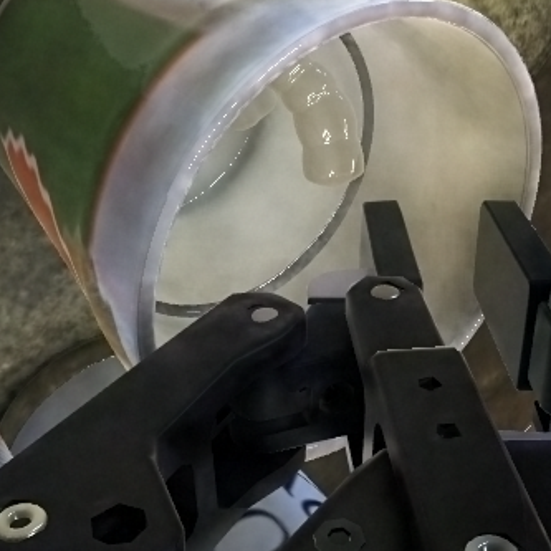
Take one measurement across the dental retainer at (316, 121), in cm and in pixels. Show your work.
Real size ≈ 1.5 cm
Edge pixels: (296, 130), (354, 107)
Apparent size = √((354 - 296)² + (130 - 107)²) = 62 px
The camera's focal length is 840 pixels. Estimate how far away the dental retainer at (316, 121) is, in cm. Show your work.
Depth = focal length × real size / apparent size = 840 × 1.5 / 62 = 20.3 cm
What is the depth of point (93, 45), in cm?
15.7
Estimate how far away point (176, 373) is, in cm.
10.9
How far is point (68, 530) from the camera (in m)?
0.083
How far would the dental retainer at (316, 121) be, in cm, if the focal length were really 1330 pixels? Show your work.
Depth = focal length × real size / apparent size = 1330 × 1.5 / 62 = 32.2 cm
